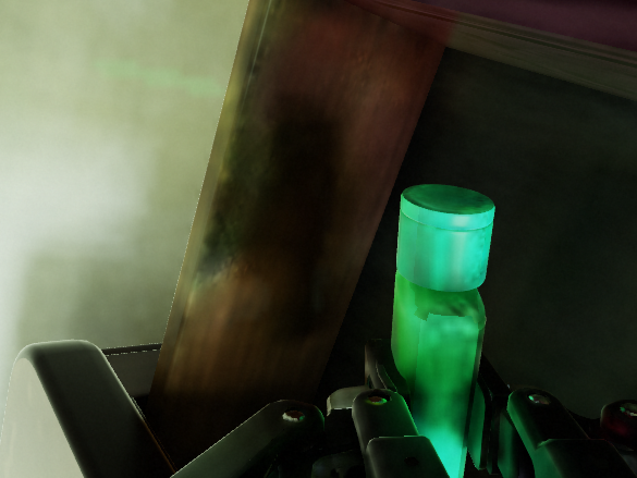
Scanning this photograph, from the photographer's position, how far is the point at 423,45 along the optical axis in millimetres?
214

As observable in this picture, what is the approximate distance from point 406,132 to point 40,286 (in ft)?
0.645

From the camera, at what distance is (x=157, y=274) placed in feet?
1.066

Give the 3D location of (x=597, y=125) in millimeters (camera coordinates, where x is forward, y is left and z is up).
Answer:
(177, -88, 36)

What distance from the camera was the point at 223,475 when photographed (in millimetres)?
96

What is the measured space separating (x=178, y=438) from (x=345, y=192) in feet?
0.397

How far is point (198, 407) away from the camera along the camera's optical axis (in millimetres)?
228

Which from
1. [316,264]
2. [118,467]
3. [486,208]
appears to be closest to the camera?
[486,208]

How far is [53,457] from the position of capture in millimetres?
187

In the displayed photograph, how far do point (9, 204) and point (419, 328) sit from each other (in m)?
0.212

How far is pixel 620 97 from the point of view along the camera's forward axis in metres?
0.172

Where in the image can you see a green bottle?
[437, 296]

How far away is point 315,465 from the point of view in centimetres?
11.3

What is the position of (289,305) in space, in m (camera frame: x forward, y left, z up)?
(0.233, 0.012, -0.028)

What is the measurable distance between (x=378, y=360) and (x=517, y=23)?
87 mm

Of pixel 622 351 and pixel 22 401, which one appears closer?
pixel 622 351

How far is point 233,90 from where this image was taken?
18.1 centimetres

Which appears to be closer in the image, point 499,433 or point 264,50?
point 499,433
